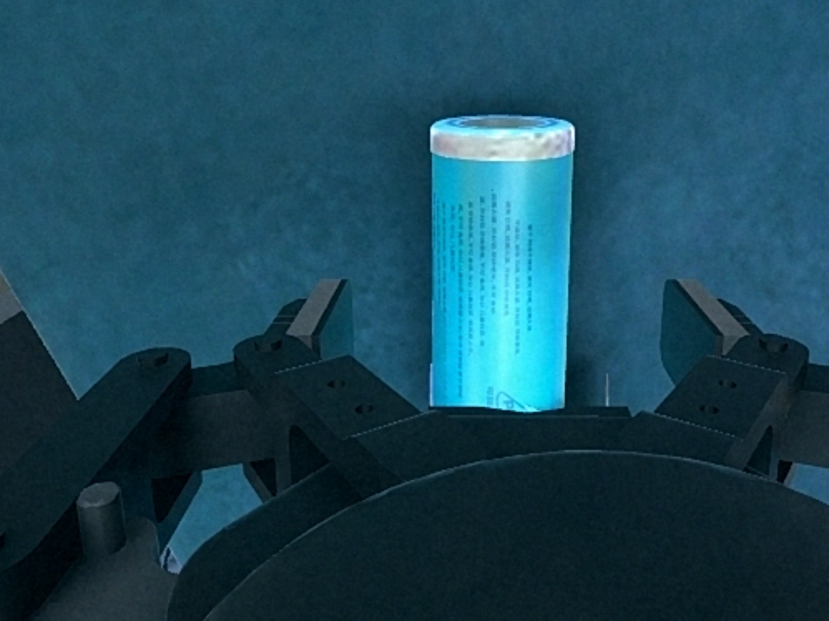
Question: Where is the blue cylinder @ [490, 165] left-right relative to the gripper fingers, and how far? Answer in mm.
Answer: left: 3

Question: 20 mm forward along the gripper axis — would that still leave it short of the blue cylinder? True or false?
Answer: true

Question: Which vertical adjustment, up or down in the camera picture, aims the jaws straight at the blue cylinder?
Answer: up

